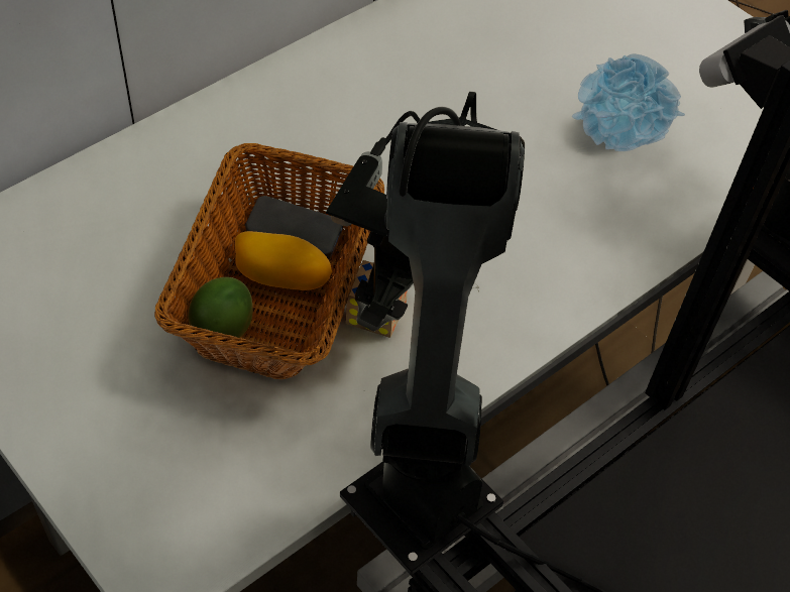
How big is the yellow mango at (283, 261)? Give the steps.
True span ≈ 11.0 cm
Endpoints: (236, 254), (330, 268)
Span in the image = sqrt((330 - 236)^2 + (268 - 254)^2) = 95 px
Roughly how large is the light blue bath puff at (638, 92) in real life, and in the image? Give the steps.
True span ≈ 12.1 cm
Endpoints: (592, 139), (664, 67)
Span in the image = sqrt((664 - 592)^2 + (139 - 67)^2) = 102 px
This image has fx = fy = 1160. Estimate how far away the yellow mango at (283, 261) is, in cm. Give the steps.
Depth = focal length * true span / span in the image = 1160 * 11.0 / 95 = 134.3 cm
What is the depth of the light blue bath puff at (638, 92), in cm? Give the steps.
Depth = focal length * true span / span in the image = 1160 * 12.1 / 102 = 137.6 cm
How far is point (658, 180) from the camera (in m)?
1.471
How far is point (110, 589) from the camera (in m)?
1.143
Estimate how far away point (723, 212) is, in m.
1.040
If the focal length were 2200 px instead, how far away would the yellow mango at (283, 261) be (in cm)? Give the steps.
Depth = focal length * true span / span in the image = 2200 * 11.0 / 95 = 254.7 cm
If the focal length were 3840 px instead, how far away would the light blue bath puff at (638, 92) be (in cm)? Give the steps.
Depth = focal length * true span / span in the image = 3840 * 12.1 / 102 = 455.5 cm
